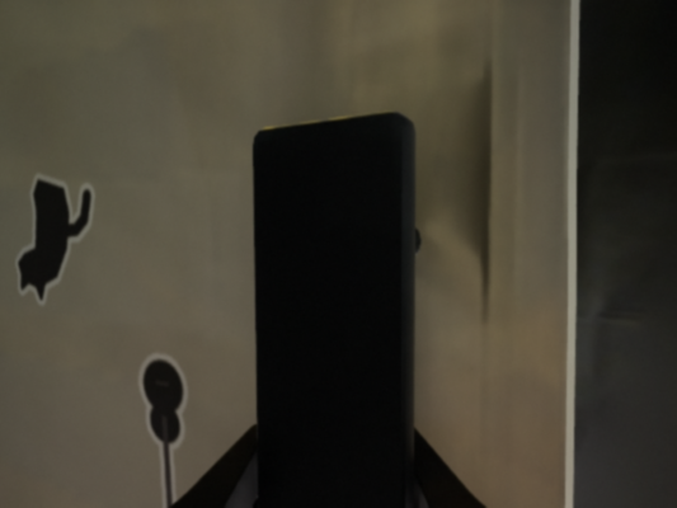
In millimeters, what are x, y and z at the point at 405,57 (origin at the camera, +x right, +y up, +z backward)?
(15, 44, -114)

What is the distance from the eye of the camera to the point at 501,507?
0.110m

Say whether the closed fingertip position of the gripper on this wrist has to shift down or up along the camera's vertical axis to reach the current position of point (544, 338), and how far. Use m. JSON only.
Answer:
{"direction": "up", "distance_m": 0.025}

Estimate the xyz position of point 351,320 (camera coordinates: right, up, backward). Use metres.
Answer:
(0.002, -0.011, -0.084)

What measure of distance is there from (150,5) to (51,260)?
0.323 feet

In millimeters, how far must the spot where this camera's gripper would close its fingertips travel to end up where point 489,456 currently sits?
35

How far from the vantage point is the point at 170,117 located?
0.151 meters

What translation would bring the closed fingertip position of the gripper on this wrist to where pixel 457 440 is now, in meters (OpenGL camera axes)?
(0.028, 0.000, -0.003)

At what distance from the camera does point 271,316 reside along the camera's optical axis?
9.2 cm

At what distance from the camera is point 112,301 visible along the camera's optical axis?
170 millimetres

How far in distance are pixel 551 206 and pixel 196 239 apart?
0.318 feet

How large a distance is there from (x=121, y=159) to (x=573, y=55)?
13.4cm

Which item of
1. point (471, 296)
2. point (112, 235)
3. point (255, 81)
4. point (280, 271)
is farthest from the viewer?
point (112, 235)

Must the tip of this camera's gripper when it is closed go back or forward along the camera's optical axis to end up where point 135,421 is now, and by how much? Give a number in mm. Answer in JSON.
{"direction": "forward", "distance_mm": 55}

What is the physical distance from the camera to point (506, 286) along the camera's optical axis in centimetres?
10.8

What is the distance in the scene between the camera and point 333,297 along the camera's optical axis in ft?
0.279

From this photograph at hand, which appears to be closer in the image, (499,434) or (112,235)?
(499,434)

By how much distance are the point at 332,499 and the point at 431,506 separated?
0.071ft

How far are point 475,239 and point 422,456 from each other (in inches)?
1.86

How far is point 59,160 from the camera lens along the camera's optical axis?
0.595ft

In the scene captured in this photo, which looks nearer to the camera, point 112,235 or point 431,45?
point 431,45

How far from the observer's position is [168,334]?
15.6cm

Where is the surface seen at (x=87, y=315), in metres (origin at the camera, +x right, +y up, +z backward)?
(-0.089, -0.022, -0.177)

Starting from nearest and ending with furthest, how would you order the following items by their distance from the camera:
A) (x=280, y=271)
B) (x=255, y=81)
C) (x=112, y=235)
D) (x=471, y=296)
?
(x=280, y=271)
(x=471, y=296)
(x=255, y=81)
(x=112, y=235)

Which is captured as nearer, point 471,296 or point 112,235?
point 471,296

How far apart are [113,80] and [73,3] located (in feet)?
0.118

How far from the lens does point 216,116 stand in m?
0.142
